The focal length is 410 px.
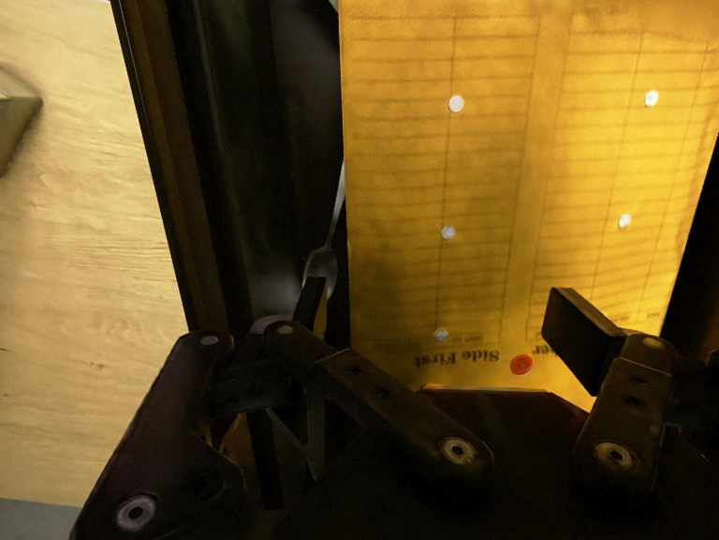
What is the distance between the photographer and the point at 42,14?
1.149 ft

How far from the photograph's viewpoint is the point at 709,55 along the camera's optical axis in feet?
0.80

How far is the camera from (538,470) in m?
0.07

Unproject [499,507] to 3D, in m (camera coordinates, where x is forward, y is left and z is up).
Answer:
(0.065, -0.022, -0.038)

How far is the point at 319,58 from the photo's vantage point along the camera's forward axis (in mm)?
310

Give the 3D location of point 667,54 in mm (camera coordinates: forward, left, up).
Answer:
(236, -179, 125)

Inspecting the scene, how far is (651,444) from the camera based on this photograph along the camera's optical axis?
7.0 centimetres

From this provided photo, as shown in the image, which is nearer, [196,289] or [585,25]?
[196,289]

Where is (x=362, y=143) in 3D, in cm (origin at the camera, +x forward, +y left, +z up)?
(23.3, -0.2, 7.2)

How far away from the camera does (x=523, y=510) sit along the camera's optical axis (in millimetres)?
64

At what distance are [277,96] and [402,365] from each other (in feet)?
0.73

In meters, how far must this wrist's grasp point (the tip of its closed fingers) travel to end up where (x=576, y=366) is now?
0.06

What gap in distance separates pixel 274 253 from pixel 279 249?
0.02 meters

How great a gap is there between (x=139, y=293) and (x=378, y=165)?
1.136 feet

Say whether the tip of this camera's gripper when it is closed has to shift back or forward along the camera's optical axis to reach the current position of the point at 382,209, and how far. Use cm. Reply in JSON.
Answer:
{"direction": "forward", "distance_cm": 8.1}

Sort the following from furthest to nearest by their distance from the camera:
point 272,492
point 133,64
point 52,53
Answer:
1. point 52,53
2. point 272,492
3. point 133,64

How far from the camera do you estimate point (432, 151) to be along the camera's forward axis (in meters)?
0.24

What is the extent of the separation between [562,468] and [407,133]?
7.72 inches

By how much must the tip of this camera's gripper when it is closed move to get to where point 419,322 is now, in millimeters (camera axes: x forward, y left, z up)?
(113, -12, -27)

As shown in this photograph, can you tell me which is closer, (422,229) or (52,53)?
(422,229)

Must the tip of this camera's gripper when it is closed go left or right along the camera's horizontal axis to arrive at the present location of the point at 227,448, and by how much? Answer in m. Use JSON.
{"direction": "left", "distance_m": 0.085}

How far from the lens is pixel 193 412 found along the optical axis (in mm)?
79

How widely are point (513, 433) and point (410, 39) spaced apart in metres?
0.20

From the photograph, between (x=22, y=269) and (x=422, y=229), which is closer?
(x=422, y=229)

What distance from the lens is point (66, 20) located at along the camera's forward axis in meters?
0.35

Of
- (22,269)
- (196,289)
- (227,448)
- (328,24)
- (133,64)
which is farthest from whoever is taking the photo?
(22,269)
